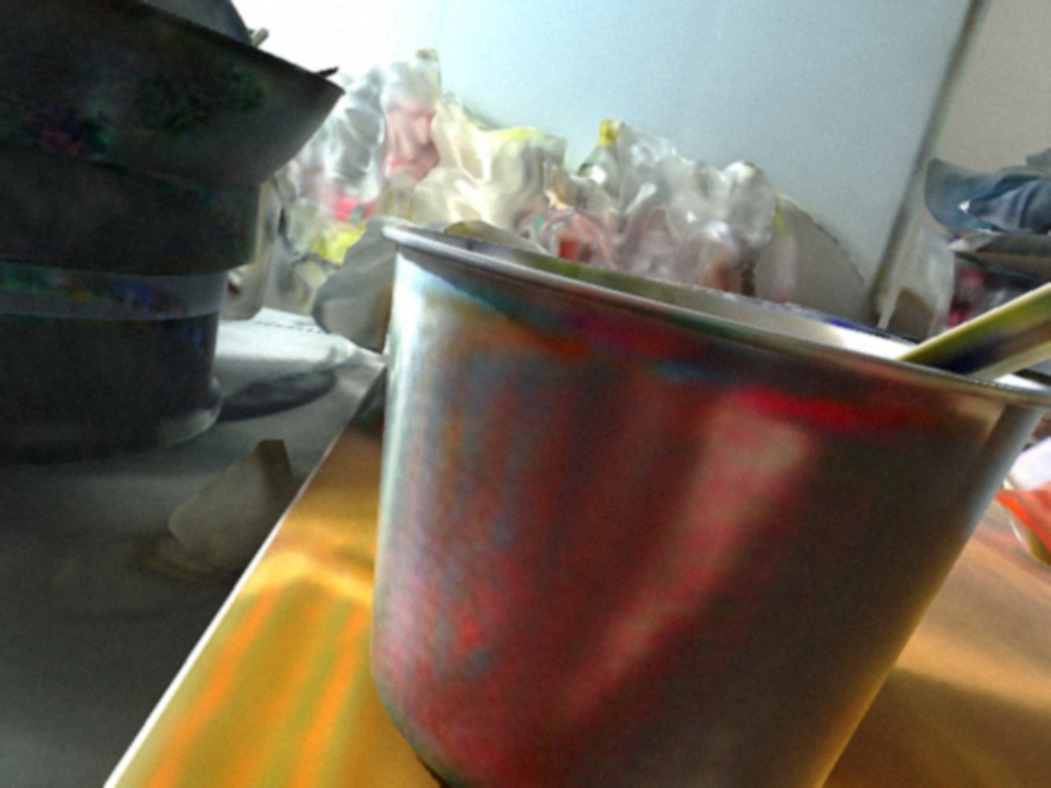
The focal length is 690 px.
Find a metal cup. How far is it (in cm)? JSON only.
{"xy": [672, 467], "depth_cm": 8.6}
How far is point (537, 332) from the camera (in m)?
0.088
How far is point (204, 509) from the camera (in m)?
0.293
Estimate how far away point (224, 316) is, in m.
0.716
